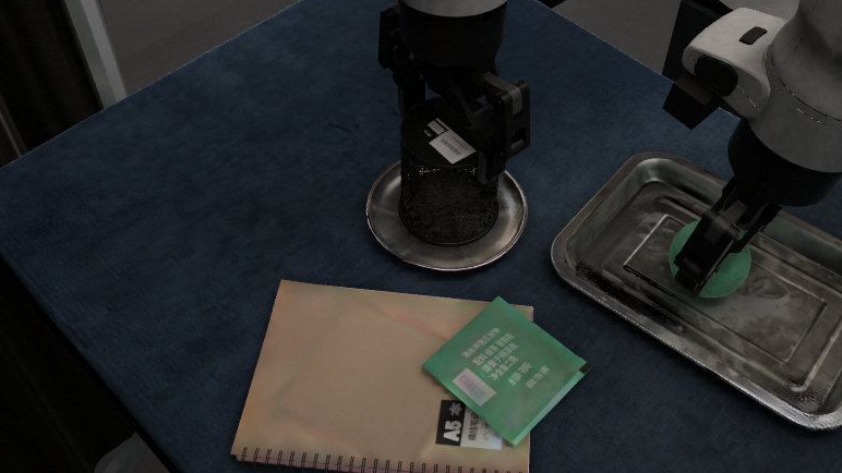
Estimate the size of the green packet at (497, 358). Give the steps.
Real size ≈ 8.9 cm
Endpoints: (463, 328), (553, 407)
Apparent size = sqrt((553 - 463)^2 + (407 - 328)^2) = 120 px
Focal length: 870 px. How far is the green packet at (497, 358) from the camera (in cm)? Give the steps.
Depth = focal length * real size / apparent size = 870 * 8.9 / 120 = 64.5 cm
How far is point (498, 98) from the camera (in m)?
0.599
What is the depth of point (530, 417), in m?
0.615
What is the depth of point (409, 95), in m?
0.707
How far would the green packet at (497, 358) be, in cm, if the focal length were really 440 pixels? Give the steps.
Depth = focal length * real size / apparent size = 440 * 8.9 / 120 = 32.6 cm
